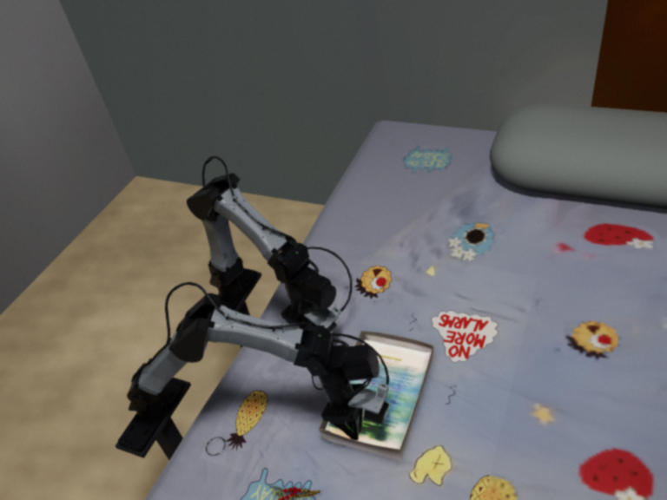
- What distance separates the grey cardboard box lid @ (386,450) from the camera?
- Roughly 1.32 m
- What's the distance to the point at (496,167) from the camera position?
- Roughly 1.88 m
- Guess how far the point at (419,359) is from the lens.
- Roughly 1.51 m
